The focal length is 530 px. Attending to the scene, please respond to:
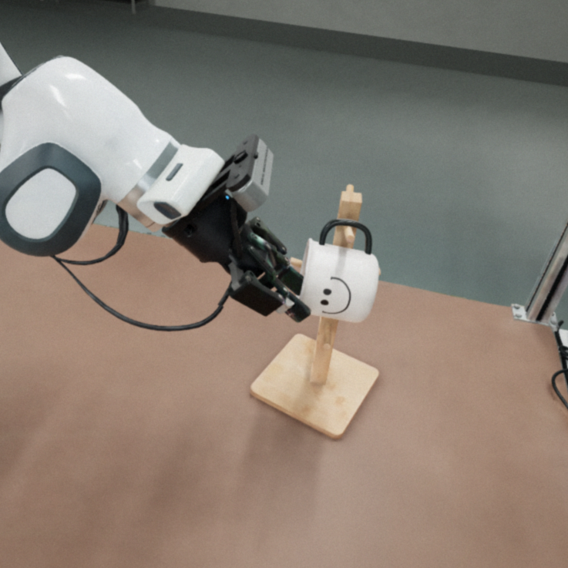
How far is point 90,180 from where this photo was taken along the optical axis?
0.474m

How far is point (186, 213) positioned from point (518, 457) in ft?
2.027

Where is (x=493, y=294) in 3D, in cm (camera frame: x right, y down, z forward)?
(94.2, 4.9, 236.6)

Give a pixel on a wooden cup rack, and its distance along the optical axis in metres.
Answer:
(334, 390), 0.830 metres

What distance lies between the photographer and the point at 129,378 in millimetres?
827

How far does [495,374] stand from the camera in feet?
2.979

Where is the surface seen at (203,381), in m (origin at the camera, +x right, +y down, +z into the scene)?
(-0.129, 0.155, 0.837)

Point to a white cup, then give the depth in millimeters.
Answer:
(331, 287), 611 millimeters

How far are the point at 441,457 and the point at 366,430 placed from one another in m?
0.113

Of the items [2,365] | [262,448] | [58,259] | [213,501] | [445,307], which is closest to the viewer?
[58,259]

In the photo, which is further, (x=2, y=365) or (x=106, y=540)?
(x=2, y=365)

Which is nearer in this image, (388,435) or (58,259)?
(58,259)

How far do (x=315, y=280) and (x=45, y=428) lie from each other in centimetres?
44.9

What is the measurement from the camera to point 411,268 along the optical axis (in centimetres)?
247.6

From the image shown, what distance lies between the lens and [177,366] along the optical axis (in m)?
0.857

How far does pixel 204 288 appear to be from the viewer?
3.361 ft

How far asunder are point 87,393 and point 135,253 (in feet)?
1.238

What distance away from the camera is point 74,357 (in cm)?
85.1

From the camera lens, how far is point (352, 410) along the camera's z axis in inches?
31.56
